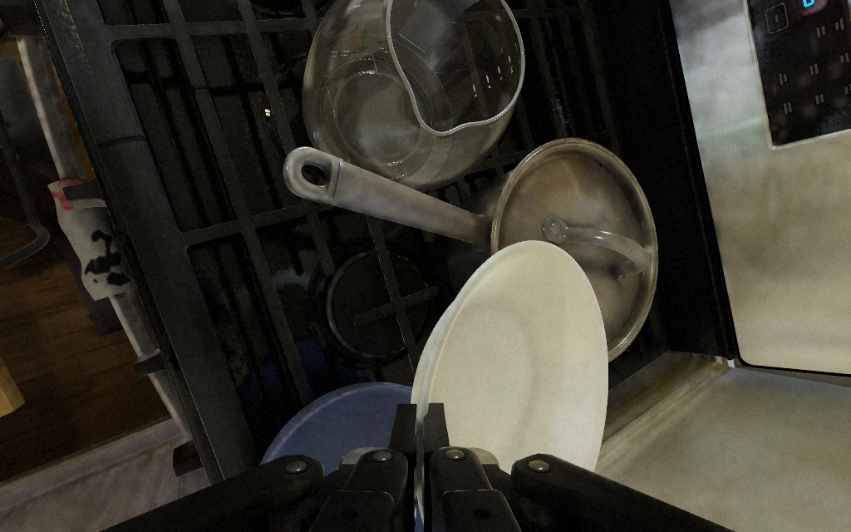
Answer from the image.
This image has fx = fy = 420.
<question>I'm trying to aim at the saucepan at [356, 193] — tell me the sideways and up/down shift. Answer in cm.</question>
<answer>Just 4.0 cm to the left and 10.1 cm up.</answer>
<question>What's the camera depth reading for the saucepan at [356, 193]? Answer in cm.</question>
<answer>About 25.1 cm.</answer>
<question>fingertips to the stove grate at [105, 102] under 10 cm? (Y/N)</question>
<answer>N</answer>
